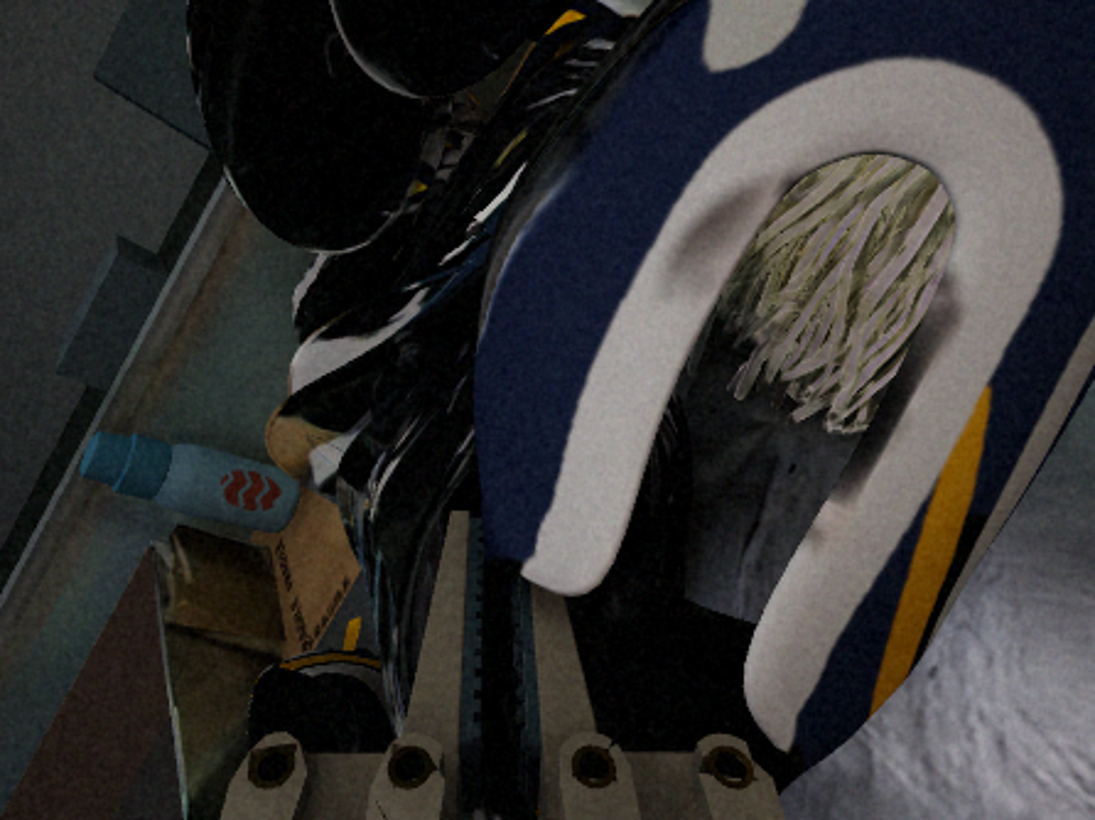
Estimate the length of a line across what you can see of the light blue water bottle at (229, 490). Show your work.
Real size ~ 13.1 cm
Endpoints: (167, 472), (296, 509)
Apparent size = sqrt((296 - 167)**2 + (509 - 472)**2) = 134 px
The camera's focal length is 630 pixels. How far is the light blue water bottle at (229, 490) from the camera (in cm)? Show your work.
Distance from the camera = focal length * real size / apparent size = 630 * 13.1 / 134 = 61.6 cm
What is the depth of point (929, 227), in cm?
28.2
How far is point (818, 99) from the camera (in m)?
0.112
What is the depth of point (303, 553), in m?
0.630
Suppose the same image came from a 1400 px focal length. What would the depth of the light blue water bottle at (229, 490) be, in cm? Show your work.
Distance from the camera = focal length * real size / apparent size = 1400 * 13.1 / 134 = 136.9 cm
